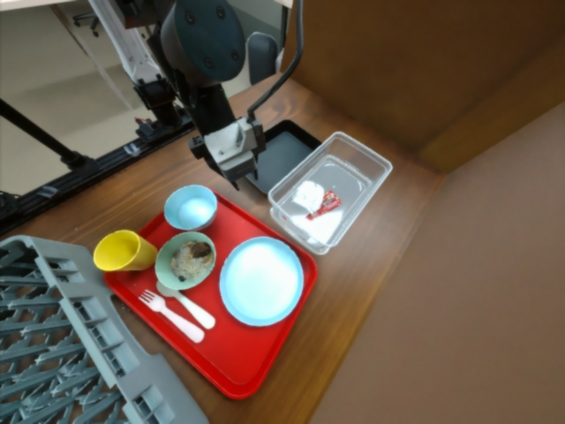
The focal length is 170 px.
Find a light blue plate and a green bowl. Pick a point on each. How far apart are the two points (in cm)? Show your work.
Light blue plate: pixel (268, 283), depth ≈ 39.4 cm
Green bowl: pixel (178, 240), depth ≈ 38.8 cm
Gap in the image plane ≈ 23.0 cm
Depth gap = 39.4 − 38.8 = 0.6 cm
Distance = √(gap in the image plane² + depth gap²) = √(23.0² + 0.6²) = 23.0 cm
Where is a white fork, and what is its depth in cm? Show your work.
Position in the image: (189, 329)
Edge pixels: (143, 292), (202, 340)
Span in the image = √((202 − 143)² + (340 − 292)²) = 76 px
Actual span ≈ 16.0 cm
Distance = focal length × actual span / span in the image = 170 × 16.0 / 76 = 35.8 cm
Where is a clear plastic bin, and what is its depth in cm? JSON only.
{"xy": [336, 158], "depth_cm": 54.9}
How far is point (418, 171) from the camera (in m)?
0.598
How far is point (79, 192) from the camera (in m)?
0.450
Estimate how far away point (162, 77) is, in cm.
41.3
